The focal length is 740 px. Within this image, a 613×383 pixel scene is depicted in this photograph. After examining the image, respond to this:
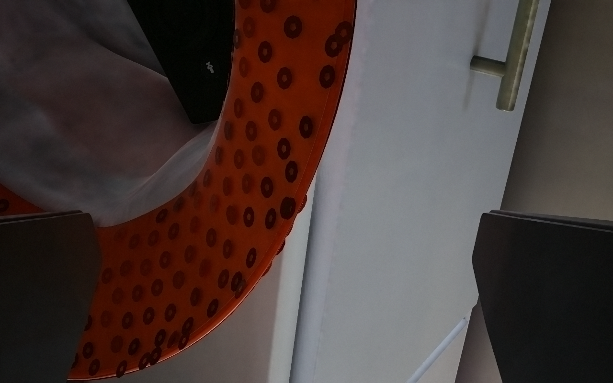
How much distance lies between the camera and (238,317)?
0.320 meters

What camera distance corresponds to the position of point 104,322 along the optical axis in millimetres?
197

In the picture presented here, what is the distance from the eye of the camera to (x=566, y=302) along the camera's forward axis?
3.27 inches

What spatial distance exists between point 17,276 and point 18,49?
0.216m

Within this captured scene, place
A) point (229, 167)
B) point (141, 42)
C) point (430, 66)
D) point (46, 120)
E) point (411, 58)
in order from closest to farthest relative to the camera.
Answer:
point (229, 167) → point (46, 120) → point (141, 42) → point (411, 58) → point (430, 66)

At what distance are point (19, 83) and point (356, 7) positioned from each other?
169mm

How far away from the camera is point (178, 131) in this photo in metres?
0.269

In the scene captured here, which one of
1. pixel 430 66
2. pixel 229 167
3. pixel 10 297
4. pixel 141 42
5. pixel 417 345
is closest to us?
pixel 10 297

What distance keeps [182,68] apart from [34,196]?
71mm

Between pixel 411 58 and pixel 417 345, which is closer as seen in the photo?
pixel 411 58

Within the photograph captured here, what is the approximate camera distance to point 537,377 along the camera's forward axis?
0.094m

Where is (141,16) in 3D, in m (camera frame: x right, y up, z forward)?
(-0.060, 0.063, 0.266)

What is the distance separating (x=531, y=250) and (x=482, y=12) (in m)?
0.309

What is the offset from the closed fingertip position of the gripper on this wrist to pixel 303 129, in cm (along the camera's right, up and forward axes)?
(0.3, 1.9, 2.6)

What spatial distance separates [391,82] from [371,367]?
0.555ft

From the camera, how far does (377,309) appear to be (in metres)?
0.381

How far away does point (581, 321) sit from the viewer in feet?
0.260

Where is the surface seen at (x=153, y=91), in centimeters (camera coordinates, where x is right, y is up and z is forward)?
(-5.8, 3.8, 27.8)

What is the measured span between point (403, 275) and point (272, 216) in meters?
0.256

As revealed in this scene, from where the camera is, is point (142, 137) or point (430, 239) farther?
point (430, 239)

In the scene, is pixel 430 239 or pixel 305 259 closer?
pixel 305 259

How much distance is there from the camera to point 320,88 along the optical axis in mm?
145

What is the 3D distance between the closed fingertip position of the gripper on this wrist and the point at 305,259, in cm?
19.9

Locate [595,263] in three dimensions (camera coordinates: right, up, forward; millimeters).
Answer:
(29, -7, 75)

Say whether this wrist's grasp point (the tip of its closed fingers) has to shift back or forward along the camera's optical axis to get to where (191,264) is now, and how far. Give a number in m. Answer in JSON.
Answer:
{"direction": "forward", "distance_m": 0.059}

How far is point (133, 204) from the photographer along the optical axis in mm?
209

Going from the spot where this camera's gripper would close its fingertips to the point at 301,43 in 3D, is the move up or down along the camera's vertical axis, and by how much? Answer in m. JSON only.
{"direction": "up", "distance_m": 0.037}
